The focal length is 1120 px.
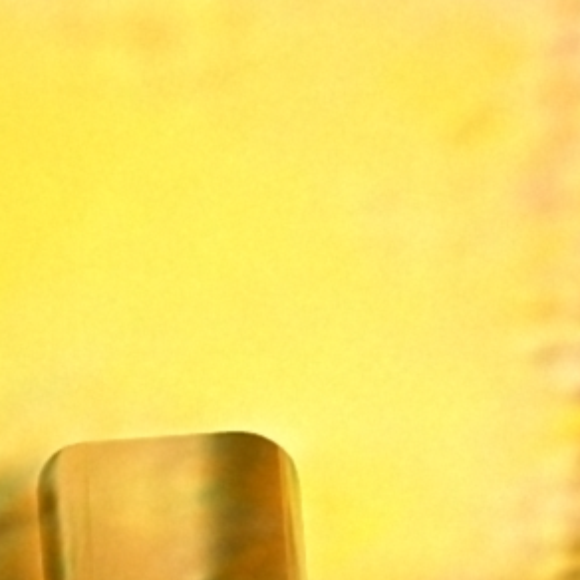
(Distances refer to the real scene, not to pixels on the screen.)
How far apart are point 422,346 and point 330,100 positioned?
0.059 feet

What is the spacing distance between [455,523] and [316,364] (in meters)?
0.016

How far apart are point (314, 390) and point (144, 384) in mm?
12

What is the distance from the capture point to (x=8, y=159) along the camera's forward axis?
0.075m

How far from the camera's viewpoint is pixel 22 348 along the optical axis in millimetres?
78

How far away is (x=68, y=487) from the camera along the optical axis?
0.091 metres

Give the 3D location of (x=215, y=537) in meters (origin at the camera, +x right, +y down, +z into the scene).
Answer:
(-0.007, 0.022, 0.099)

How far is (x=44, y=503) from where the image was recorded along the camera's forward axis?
0.274 ft

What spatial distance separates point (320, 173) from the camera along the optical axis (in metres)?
0.075

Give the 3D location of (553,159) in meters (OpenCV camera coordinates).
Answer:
(0.017, -0.008, 0.075)

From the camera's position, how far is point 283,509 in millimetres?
97

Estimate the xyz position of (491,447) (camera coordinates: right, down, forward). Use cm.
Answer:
(1.4, 1.1, 8.0)

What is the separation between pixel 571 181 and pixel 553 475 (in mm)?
21

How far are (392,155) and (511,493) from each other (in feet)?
0.085

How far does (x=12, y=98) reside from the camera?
0.242ft

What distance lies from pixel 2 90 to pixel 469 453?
0.040 m

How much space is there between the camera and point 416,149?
7.4cm

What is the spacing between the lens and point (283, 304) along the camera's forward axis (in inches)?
3.04
